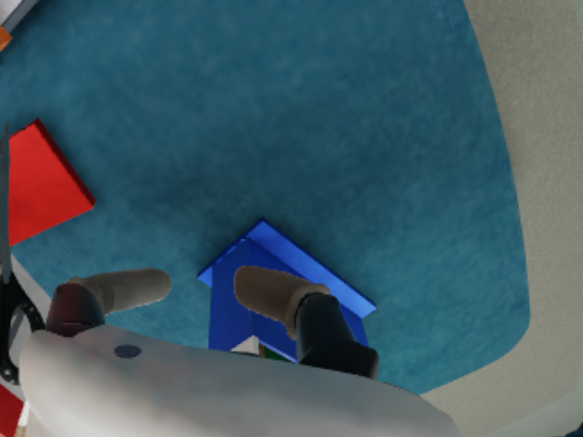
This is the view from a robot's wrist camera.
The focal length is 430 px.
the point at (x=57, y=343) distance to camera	3.3 inches
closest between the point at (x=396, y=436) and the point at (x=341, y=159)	The point at (x=396, y=436)
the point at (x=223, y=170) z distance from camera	12.8 inches
